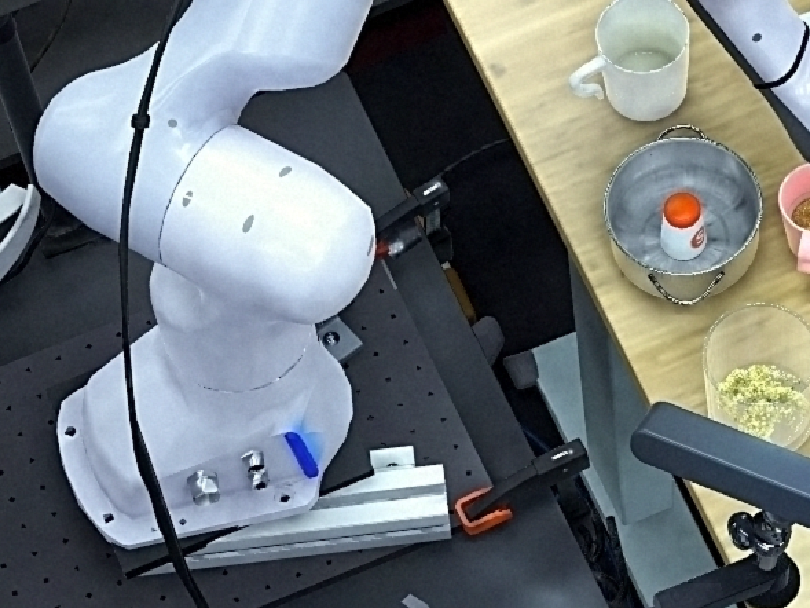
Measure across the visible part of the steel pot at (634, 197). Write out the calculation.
Physical size ≈ 12.6 cm
Edge pixels: (625, 275), (742, 158)
Size in the image = √((742 - 625)² + (275 - 158)²) = 165 px
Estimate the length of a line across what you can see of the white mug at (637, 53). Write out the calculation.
Physical size ≈ 7.9 cm
Edge pixels: (595, 35), (687, 75)
Size in the image = √((687 - 595)² + (75 - 35)²) = 100 px
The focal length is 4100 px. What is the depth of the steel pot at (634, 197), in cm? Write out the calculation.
Depth = focal length · physical size / size in the image = 4100 · 12.6 / 165 = 313.1 cm
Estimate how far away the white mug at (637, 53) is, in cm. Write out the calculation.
Depth = focal length · physical size / size in the image = 4100 · 7.9 / 100 = 323.9 cm
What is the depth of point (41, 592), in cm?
311.7
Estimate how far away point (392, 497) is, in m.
3.113
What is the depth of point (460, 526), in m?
3.135
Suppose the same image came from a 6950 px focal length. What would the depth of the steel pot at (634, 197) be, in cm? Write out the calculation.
Depth = focal length · physical size / size in the image = 6950 · 12.6 / 165 = 530.7 cm
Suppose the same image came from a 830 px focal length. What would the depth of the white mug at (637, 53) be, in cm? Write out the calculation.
Depth = focal length · physical size / size in the image = 830 · 7.9 / 100 = 65.6 cm
